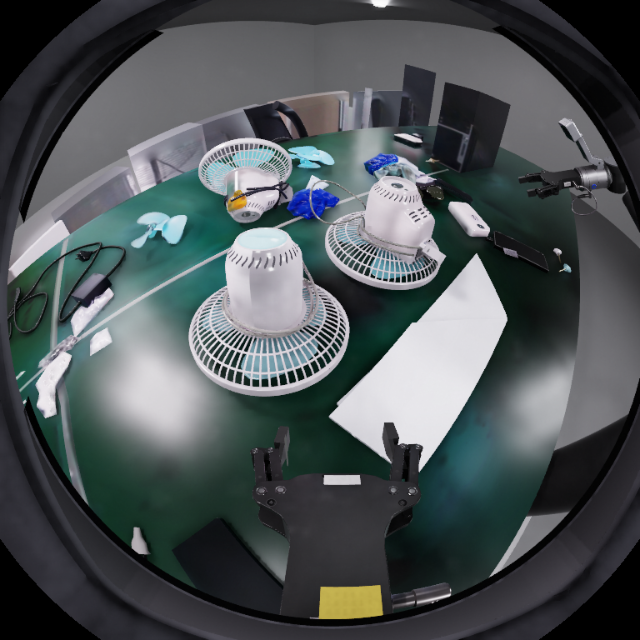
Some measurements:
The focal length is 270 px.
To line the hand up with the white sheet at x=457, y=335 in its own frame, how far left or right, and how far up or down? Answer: right by 180mm, up by 18mm
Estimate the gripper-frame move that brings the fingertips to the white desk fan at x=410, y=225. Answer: right by 111mm, up by 173mm, forward by 227mm
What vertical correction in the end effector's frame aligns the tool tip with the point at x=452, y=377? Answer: down by 24mm
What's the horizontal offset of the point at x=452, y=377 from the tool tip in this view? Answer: right by 156mm
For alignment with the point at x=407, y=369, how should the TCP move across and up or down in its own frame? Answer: right by 93mm, down by 13mm
